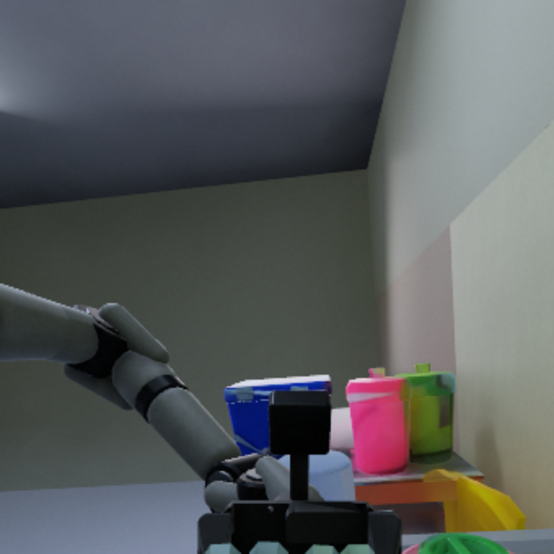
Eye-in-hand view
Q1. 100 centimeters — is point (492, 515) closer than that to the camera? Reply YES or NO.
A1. YES

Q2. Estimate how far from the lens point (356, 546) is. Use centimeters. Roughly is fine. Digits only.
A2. 8

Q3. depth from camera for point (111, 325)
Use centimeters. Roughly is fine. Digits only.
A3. 52

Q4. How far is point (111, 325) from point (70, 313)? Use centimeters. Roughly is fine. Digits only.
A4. 6

